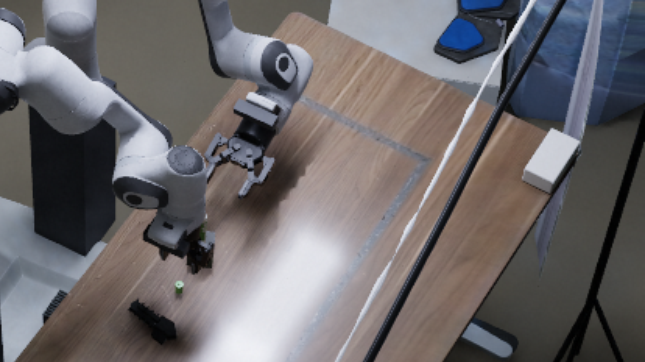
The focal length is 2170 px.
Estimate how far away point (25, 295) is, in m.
5.058
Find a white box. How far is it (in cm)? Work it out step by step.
Location: (561, 144)
Opposite edges: (533, 187), (567, 135)
Span in the image = √((567 − 533)² + (187 − 135)²) = 62 px
Actual span ≈ 14.0 cm
Depth = focal length × actual span / span in the image = 2170 × 14.0 / 62 = 490.0 cm
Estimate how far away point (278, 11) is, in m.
6.030
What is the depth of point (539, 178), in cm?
461.9
